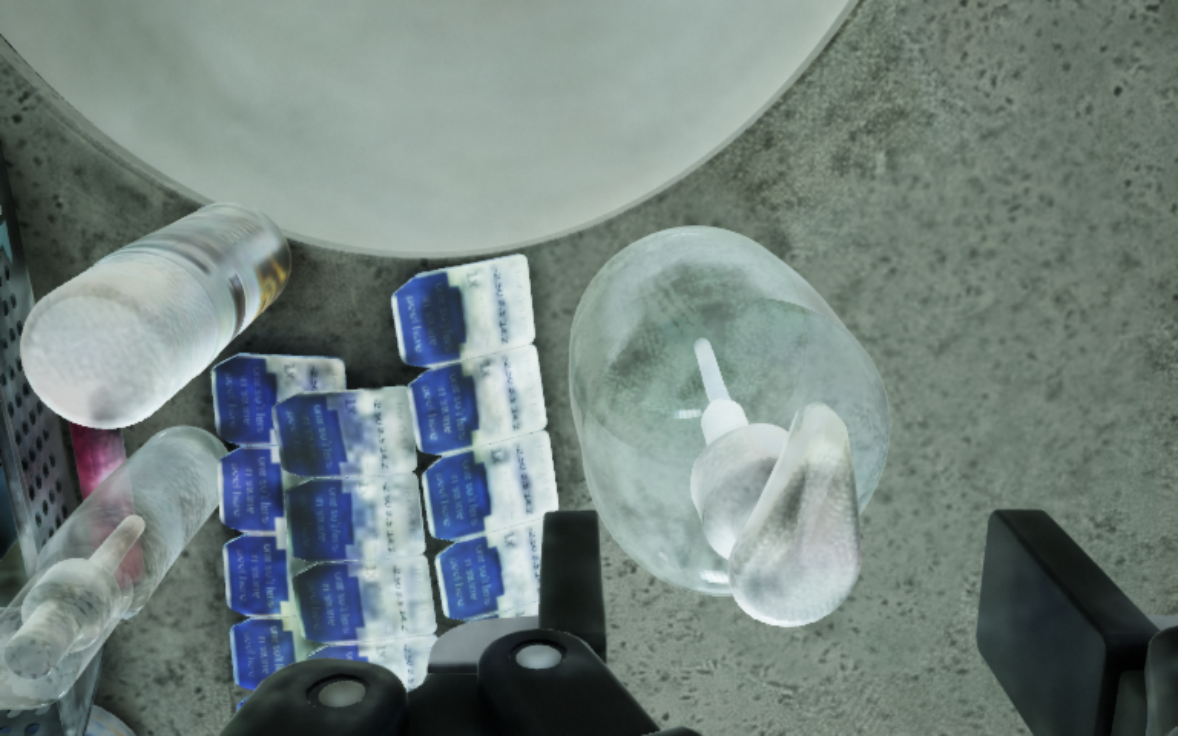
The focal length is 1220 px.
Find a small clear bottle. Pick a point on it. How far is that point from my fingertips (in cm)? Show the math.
Where the fingertips would meet: at (782, 560), depth: about 17.1 cm
Small clear bottle: at (172, 506), depth: about 34.4 cm
Forward = object depth - fingertip depth = 34.4 - 17.1 = 17.3 cm
Right of the fingertips: about -14.4 cm
Down from the fingertips: about 1.2 cm
Total distance = sqrt(forward^2 + right^2 + down^2) = sqrt(17.3^2 + (-14.4)^2 + 1.2^2) = 22.5 cm
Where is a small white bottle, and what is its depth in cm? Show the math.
Pixel: (240, 273)
Opposite edges: (166, 225), (254, 320)
Span in the image = sqrt((254 - 166)^2 + (320 - 225)^2) = 129 px
Real span: about 3.4 cm
Depth = focal length * real span / span in the image = 1220 * 3.4 / 129 = 32.2 cm
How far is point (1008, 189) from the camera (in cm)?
38.4
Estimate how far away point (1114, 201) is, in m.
0.386
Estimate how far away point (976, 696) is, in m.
0.434
